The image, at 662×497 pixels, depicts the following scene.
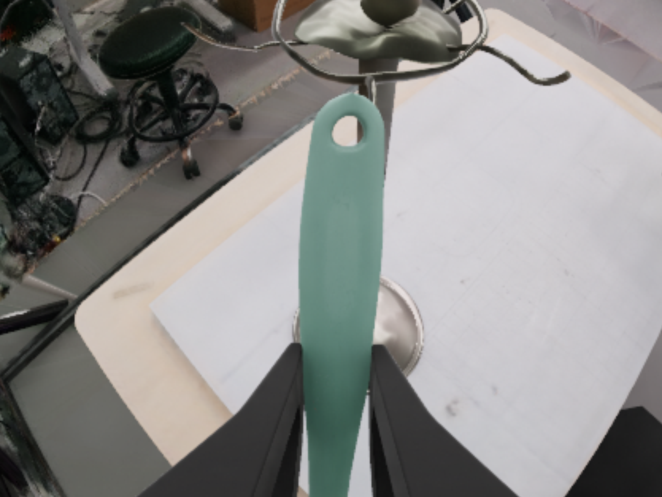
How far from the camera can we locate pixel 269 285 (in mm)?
556

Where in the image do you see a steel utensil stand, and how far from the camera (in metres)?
(386, 21), 0.166 metres

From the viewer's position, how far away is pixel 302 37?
0.17m

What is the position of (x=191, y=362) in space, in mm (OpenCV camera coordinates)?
(-168, 137, 528)

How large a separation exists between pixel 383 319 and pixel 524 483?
0.25 metres

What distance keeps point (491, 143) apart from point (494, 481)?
670 mm

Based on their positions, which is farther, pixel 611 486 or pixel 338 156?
pixel 611 486

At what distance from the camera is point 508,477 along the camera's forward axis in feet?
1.43

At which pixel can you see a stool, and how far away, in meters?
(161, 32), 1.147 meters

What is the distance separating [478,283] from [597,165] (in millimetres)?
308

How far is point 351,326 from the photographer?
0.10 meters

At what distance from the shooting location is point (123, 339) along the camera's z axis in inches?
21.33

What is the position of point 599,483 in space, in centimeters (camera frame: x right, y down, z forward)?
(52.7, 47.1, 72.8)

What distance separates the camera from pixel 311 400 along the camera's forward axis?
106 millimetres

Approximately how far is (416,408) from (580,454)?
19.71 inches

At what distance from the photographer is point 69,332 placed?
3.812 feet

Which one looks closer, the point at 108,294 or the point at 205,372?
the point at 205,372

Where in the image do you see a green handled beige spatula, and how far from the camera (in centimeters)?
(332, 362), 10.2 centimeters

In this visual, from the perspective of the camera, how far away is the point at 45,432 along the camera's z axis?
101.9 centimetres

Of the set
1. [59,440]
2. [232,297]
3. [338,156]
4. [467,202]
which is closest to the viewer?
[338,156]
